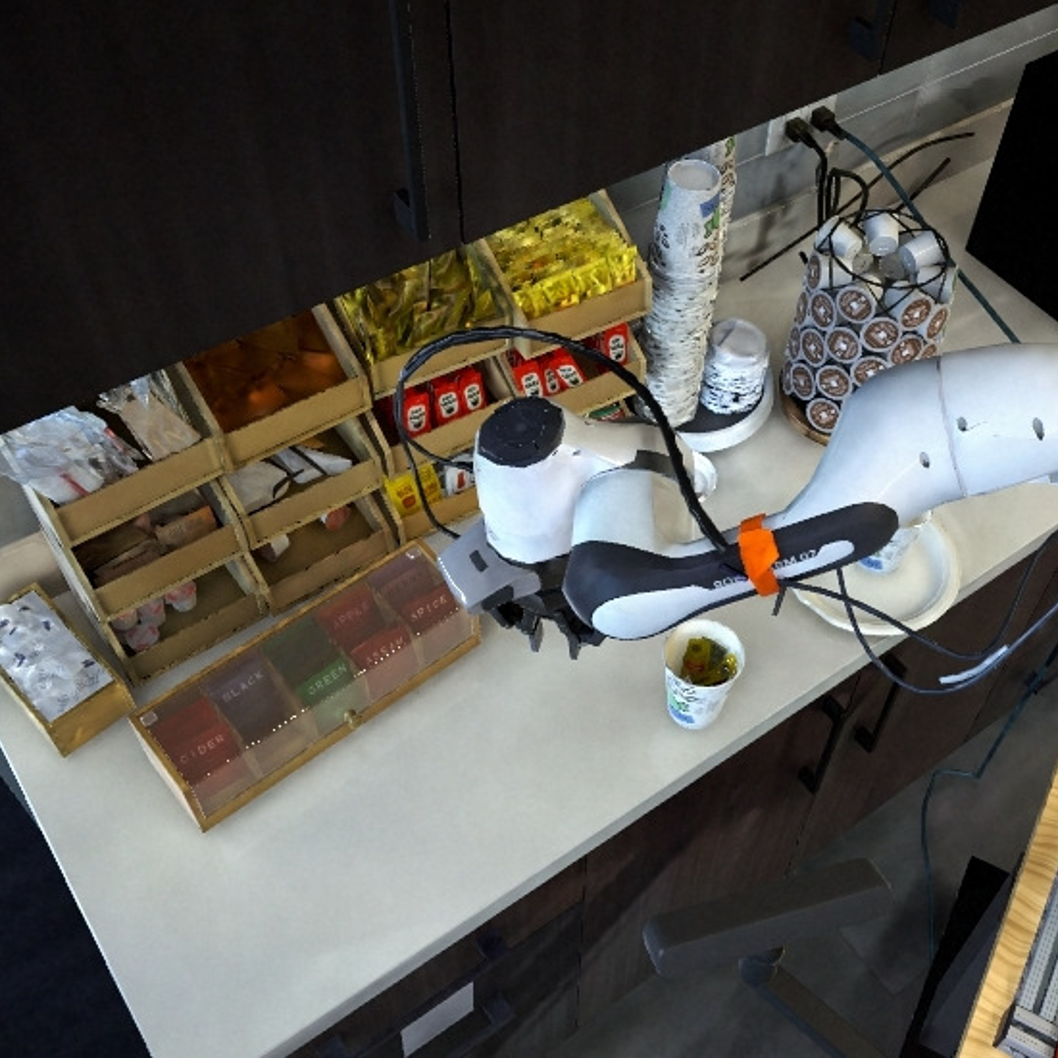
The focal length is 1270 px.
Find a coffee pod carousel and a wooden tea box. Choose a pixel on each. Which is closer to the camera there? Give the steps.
Coffee pod carousel: at (839, 297), depth ≈ 152.5 cm
Wooden tea box: at (301, 697), depth ≈ 130.4 cm
Comparison: 130.4 < 152.5
Answer: wooden tea box
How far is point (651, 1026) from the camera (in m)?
2.049
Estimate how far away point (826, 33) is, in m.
1.096
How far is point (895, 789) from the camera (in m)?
2.179
